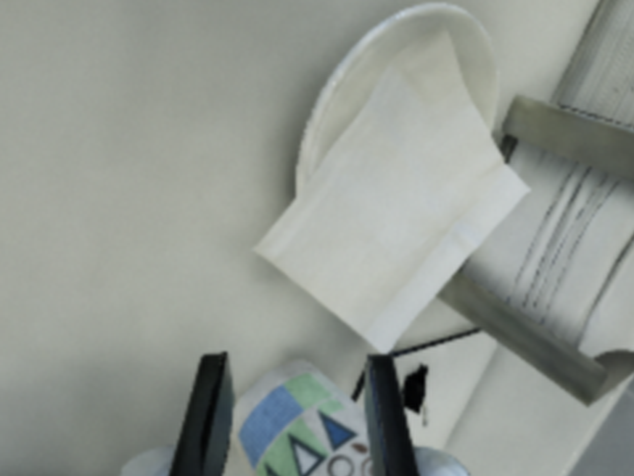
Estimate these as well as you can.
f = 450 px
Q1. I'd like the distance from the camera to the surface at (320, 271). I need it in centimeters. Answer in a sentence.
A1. I'd say 19.4 cm.

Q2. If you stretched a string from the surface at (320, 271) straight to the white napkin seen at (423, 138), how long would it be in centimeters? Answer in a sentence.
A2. That's roughly 8.0 cm.

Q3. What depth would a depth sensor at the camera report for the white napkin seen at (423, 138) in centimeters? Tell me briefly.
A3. Roughly 21.0 cm from the viewpoint.

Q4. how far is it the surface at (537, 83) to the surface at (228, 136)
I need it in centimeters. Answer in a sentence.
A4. They're about 21.2 cm apart.

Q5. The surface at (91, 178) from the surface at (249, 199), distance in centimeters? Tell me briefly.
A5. Just about 6.1 cm.

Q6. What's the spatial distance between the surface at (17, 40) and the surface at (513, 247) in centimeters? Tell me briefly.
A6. About 26.6 cm.

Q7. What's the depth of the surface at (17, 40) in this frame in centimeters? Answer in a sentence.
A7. Its depth is about 11.0 cm.

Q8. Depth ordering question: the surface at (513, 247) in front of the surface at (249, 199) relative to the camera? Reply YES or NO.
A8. NO.

